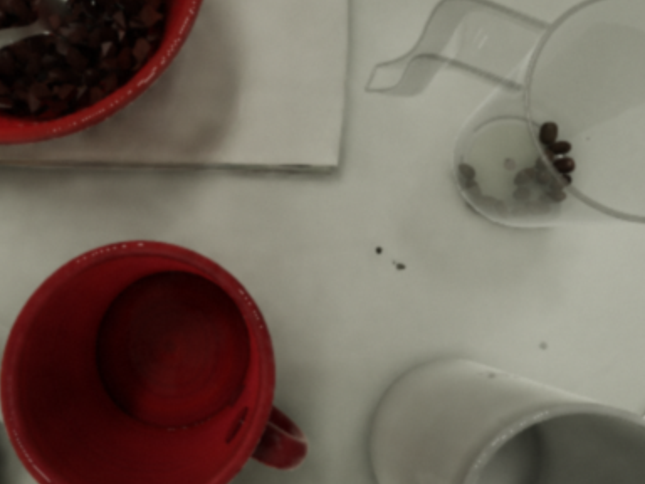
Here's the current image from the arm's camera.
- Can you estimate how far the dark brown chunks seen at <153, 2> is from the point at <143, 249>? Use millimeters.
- 133 mm
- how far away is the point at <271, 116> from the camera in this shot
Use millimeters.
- 246 mm
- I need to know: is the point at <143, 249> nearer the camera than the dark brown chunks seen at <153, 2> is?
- yes
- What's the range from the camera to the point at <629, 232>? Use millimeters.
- 275 mm
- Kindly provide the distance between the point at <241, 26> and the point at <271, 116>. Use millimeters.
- 53 mm
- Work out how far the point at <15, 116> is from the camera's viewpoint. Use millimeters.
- 214 mm
